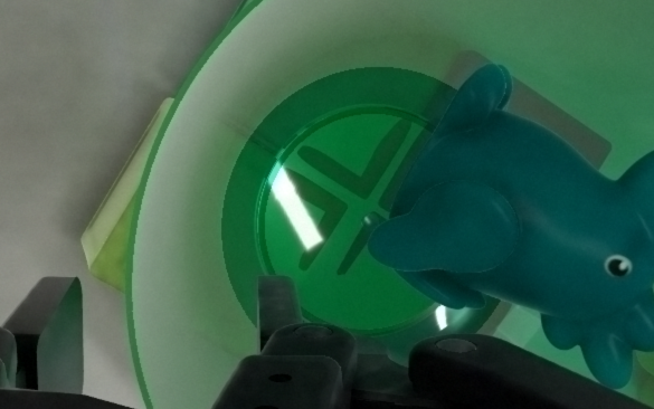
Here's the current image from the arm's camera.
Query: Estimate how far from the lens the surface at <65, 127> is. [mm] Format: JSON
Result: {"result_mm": 327}
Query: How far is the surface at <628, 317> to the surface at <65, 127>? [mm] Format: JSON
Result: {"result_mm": 177}
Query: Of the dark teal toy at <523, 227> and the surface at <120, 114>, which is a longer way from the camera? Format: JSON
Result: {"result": "surface at <120, 114>"}
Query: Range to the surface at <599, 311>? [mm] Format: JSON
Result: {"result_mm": 260}
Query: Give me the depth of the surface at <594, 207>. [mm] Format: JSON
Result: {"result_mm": 255}
